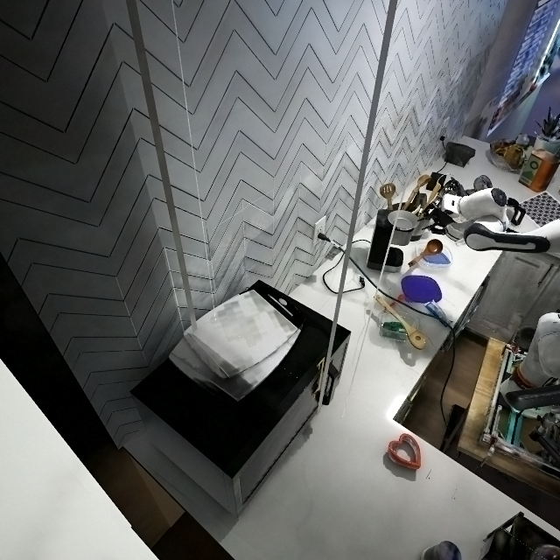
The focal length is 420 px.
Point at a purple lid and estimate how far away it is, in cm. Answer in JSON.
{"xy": [410, 283], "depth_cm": 190.2}
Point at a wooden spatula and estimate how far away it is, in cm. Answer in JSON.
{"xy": [422, 337], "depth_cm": 159.2}
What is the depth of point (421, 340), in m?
1.58
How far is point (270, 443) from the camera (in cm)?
111.4
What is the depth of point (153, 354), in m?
1.26
